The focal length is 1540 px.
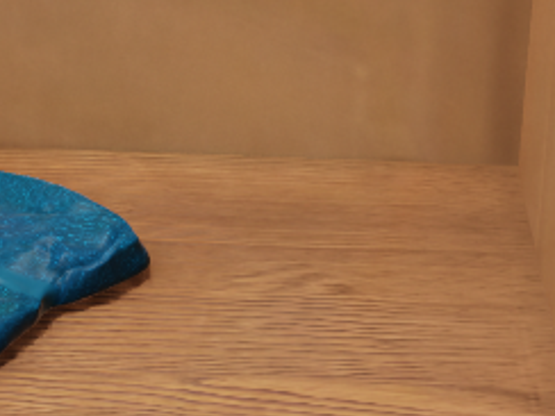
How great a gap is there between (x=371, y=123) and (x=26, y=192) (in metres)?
0.340

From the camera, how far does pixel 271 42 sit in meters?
1.393

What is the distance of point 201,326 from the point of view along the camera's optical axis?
1.171m

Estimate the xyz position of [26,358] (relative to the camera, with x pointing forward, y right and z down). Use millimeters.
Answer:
(1125, -183, 109)

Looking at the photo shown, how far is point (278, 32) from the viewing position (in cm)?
138.9

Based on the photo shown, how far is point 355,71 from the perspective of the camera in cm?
140.4

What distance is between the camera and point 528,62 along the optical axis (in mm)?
1373

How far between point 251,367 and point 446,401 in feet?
0.477

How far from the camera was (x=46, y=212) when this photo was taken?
1.237 m

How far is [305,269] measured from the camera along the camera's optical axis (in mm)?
1255

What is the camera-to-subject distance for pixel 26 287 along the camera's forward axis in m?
1.161

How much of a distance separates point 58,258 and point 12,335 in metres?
0.082

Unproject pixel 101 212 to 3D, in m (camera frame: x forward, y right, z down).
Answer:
(1.231, -0.140, 0.004)

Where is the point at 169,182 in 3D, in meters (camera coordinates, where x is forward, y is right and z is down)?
(1.388, -0.097, -0.022)

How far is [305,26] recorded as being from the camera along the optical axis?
1.386 meters
